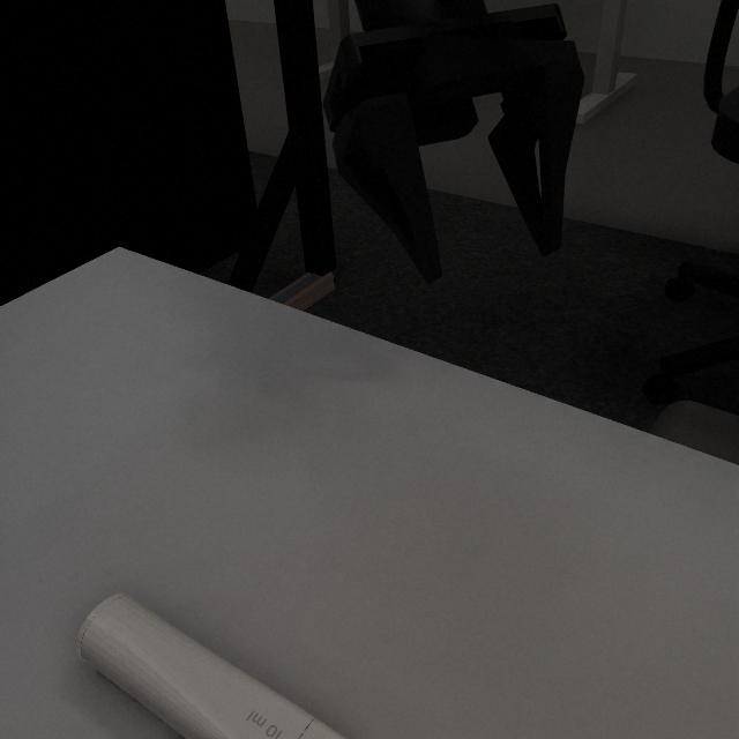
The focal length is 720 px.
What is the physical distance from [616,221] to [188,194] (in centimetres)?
107.2

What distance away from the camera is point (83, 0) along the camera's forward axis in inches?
50.21

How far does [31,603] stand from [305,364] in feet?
0.512

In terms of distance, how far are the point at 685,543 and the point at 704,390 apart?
1.142 meters

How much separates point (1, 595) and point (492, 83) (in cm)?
27.8

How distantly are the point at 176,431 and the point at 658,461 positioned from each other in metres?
0.200

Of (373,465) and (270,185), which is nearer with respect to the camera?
(373,465)

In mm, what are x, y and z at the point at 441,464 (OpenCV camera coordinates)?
(29, 38, 287)

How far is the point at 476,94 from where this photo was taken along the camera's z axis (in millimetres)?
319

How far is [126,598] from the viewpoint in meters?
0.220

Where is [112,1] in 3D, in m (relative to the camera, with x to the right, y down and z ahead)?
(-0.469, -0.671, 1.310)

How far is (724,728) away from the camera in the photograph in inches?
7.80

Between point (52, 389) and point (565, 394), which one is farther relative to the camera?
point (565, 394)

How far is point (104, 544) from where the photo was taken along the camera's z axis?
0.263m

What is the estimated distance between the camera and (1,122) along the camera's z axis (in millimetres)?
1227

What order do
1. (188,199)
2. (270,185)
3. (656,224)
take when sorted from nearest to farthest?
(270,185) → (188,199) → (656,224)

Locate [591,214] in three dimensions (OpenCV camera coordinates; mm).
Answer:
(588, -411, 1900)

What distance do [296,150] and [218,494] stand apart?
1235 mm

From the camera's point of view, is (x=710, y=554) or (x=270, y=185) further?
(x=270, y=185)

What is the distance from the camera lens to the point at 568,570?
0.796 feet

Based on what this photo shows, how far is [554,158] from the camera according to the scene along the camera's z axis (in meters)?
0.317

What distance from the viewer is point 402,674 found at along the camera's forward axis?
21.6 centimetres

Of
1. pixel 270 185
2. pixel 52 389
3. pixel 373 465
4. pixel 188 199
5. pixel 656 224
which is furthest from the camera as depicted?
pixel 656 224
